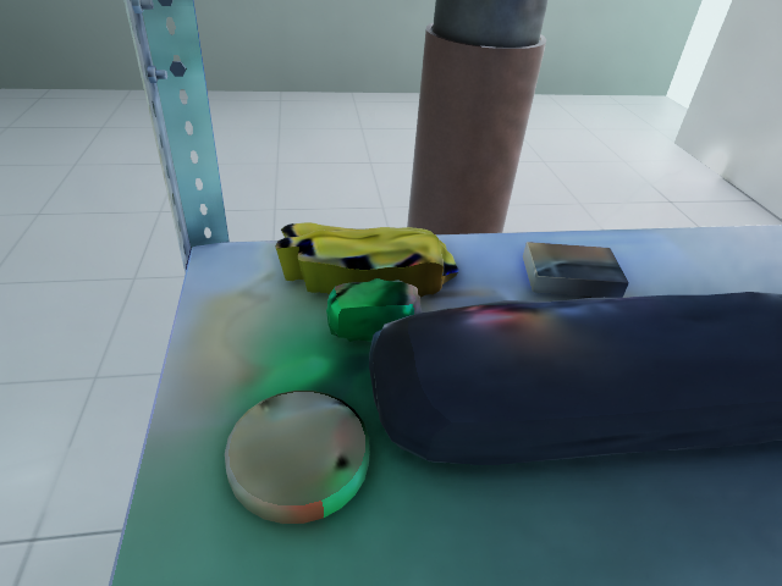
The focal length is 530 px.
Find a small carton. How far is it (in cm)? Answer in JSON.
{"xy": [589, 280], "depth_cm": 46.0}
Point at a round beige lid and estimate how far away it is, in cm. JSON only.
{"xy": [304, 449], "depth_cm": 31.1}
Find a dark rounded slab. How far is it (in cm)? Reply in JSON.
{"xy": [644, 360], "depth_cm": 34.4}
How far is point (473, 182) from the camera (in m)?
0.827
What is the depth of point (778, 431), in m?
0.336
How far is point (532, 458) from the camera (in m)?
0.315
